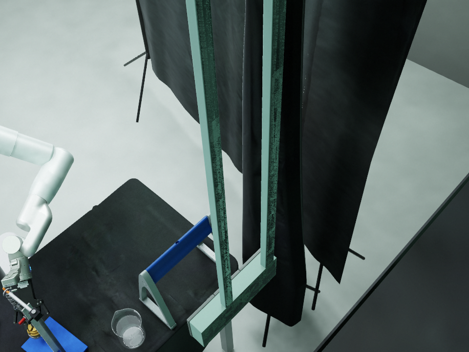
I'm wondering whether the large glass beaker is less wide than 21cm. Answer in JSON.
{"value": true}
Measure the large glass beaker for me, longest side. Measure in cm. Answer in JSON.
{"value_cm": 13}
Distance of the retort stand located at column 57, row 334 relative to the large glass beaker located at column 132, row 328? Measure in cm. Answer in JSON.
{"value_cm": 27}
Say the depth of the retort stand located at column 57, row 334. Measure in cm. Answer in JSON.
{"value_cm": 180}
